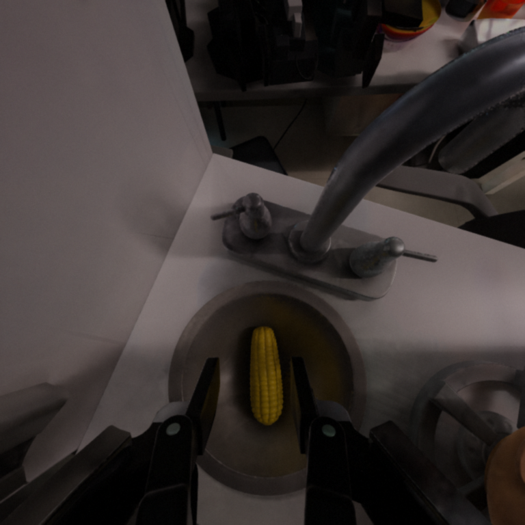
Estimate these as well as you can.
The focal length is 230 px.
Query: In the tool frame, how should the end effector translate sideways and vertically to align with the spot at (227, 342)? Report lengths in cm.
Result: 3.3 left, 5.0 down
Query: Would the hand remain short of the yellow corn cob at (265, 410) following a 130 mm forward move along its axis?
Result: no
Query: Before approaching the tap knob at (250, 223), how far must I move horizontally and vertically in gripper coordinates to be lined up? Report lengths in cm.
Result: 0.5 left, 7.5 up
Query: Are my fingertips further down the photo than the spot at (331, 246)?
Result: yes
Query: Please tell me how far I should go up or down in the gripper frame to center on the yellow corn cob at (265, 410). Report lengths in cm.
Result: 8.9 down
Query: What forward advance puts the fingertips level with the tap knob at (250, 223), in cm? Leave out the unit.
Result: 7.1
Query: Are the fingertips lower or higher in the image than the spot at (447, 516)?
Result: higher
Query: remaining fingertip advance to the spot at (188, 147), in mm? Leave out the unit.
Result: 105
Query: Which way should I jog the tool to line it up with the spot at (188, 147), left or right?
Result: left
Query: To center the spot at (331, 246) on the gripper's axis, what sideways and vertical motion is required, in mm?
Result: 64 right, 53 up
